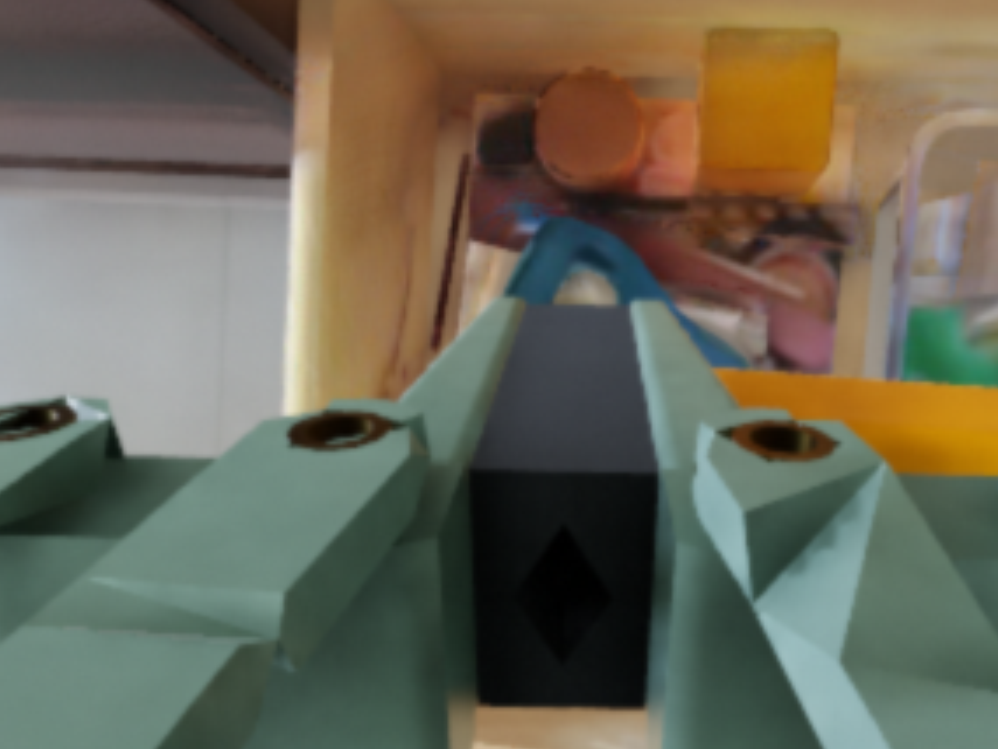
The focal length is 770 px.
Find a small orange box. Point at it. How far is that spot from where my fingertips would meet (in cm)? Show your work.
Where the fingertips would meet: pixel (576, 386), depth ≈ 10.2 cm
Small orange box: pixel (740, 127), depth ≈ 31.2 cm
Forward = object depth − fingertip depth = 31.2 − 10.2 = 21.0 cm
Right of the fingertips ≈ 6.6 cm
Down from the fingertips ≈ -10.9 cm
Total distance = √(forward² + right² + down²) = √(21.0² + 6.6² + (-10.9)²) = 24.6 cm
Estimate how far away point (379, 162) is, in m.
0.312
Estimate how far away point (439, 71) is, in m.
0.380
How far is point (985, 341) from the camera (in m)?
0.319
